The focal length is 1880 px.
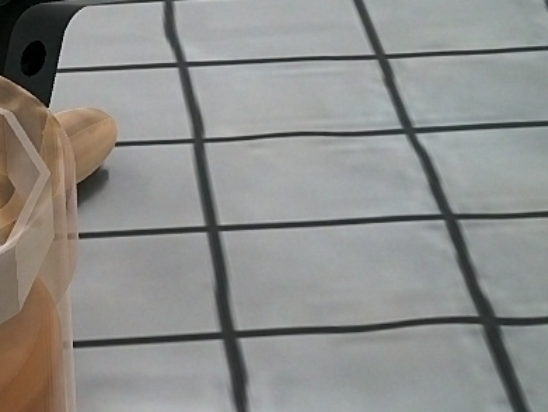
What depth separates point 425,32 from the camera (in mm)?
460

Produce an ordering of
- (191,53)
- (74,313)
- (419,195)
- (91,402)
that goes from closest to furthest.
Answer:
(91,402) < (74,313) < (419,195) < (191,53)

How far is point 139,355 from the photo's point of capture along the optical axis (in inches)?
13.31

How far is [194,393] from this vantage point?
328 mm

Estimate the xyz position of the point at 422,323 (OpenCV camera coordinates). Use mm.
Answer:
(27, 22, 349)

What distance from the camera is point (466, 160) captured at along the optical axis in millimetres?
404

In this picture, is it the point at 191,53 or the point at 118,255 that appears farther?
the point at 191,53

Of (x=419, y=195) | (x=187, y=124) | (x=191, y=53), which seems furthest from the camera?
(x=191, y=53)

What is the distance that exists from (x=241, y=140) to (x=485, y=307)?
0.081 meters

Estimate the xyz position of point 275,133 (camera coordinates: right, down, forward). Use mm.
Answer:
(0, -16, 413)

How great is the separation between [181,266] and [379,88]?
0.089 m

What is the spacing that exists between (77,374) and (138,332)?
0.055ft

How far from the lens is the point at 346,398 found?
1.074 ft

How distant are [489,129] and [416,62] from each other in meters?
0.037

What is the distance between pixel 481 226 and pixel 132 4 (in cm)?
13.3

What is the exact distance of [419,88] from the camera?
43.3 cm

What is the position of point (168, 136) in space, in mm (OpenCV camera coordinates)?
(-23, -15, 412)

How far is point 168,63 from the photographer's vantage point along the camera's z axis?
0.444 meters

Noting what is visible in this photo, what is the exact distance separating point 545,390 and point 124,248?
9.0 cm

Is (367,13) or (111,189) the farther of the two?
(367,13)

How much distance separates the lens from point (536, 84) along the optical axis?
0.436 m

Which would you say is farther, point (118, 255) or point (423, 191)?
point (423, 191)

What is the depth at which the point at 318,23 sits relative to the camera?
46.5cm
